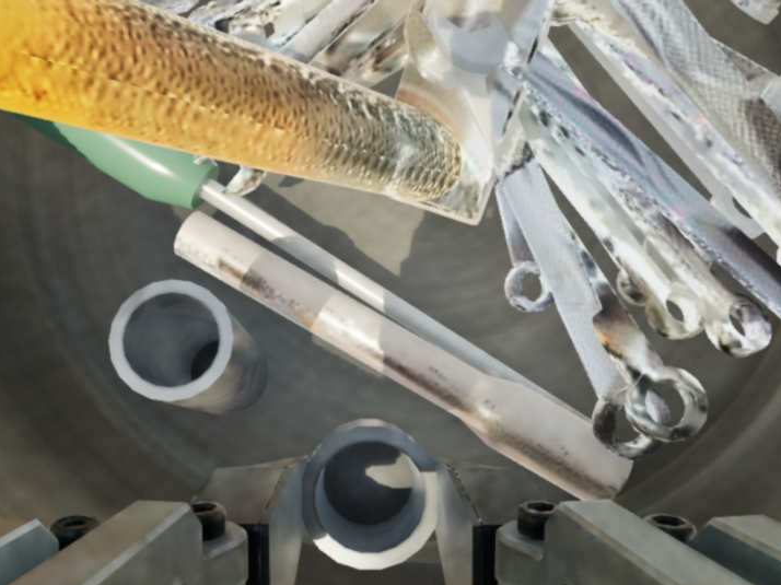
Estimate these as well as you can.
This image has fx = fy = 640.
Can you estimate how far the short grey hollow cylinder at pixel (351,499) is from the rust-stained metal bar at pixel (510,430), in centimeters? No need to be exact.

Approximately 7 centimeters.

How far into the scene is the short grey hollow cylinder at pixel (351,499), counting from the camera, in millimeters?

Approximately 143 millimeters.

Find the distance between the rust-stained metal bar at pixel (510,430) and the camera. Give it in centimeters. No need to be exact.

Approximately 20 centimeters.

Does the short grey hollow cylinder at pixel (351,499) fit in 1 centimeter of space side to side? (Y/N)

N.

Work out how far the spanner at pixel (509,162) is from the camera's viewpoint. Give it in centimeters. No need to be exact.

Approximately 18 centimeters.

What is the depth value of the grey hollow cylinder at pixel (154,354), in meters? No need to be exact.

Approximately 0.16 meters.

